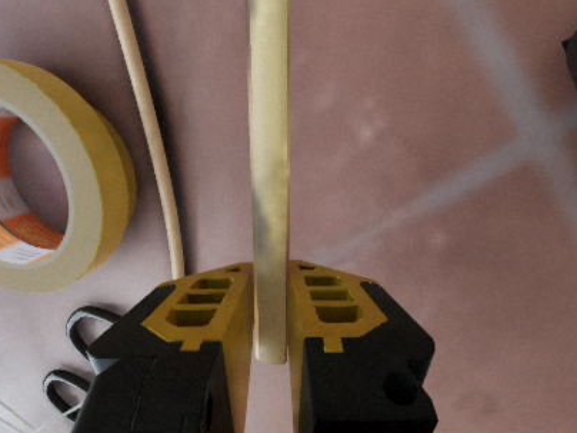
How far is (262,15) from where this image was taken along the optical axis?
91 mm

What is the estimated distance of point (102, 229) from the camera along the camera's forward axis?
0.500 ft

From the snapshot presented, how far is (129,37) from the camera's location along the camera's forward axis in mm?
147

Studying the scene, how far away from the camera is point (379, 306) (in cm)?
8.4

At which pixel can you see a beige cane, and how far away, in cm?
(172, 213), 17.4 cm

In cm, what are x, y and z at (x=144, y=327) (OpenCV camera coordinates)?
(-3.0, 2.4, 7.2)

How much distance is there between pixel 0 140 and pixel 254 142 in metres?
0.171

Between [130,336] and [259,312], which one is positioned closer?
[130,336]

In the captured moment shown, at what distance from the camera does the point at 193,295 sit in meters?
0.094

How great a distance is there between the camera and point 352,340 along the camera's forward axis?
67 mm

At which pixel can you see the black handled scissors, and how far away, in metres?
[80,349], 0.218 metres

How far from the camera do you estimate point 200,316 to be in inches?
3.31

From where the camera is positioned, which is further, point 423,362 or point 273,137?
point 273,137

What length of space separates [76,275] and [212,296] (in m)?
0.105

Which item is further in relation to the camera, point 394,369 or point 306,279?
point 306,279

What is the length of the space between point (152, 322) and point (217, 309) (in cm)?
1.5

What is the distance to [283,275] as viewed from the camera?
11.1 cm

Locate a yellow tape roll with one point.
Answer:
[73, 132]

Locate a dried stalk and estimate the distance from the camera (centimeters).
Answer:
(259, 35), 9.2 centimeters

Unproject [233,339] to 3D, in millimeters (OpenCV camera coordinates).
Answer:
(-13, 29, 82)
